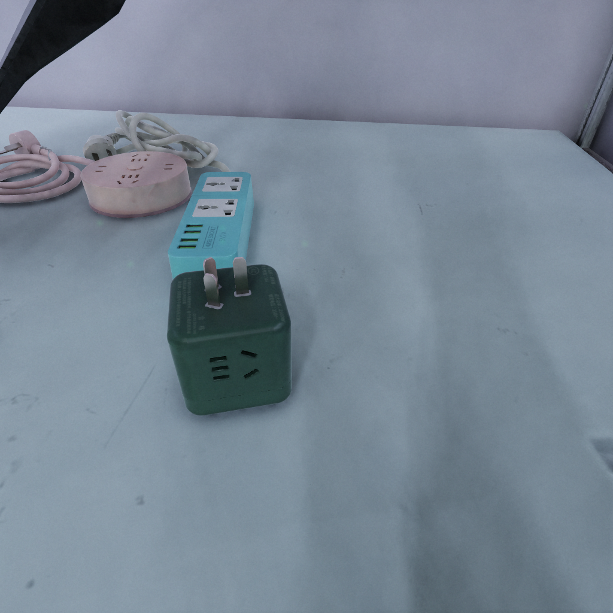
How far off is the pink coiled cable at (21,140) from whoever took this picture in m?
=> About 0.471 metres.
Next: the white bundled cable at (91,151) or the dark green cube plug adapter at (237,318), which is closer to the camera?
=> The dark green cube plug adapter.
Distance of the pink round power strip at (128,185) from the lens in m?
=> About 0.378 metres.
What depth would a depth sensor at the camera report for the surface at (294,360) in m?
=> About 0.250 metres.
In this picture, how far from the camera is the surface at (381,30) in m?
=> About 0.604 metres.
